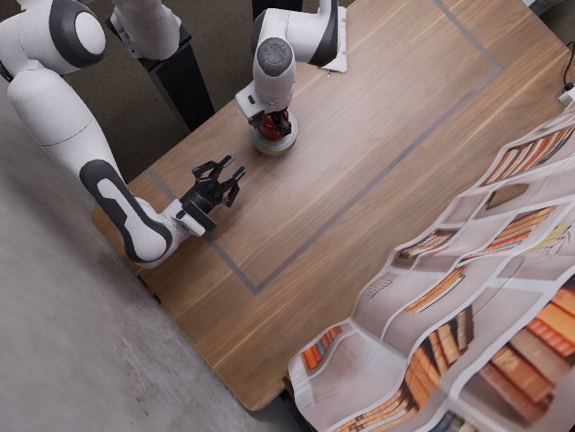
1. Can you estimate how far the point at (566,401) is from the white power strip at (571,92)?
122.8 centimetres
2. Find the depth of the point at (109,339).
76.0 centimetres
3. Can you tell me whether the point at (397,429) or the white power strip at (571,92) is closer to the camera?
the point at (397,429)
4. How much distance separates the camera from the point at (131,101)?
211.3 centimetres
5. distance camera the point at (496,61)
128.7 centimetres
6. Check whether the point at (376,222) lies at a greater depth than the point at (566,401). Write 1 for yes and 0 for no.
1
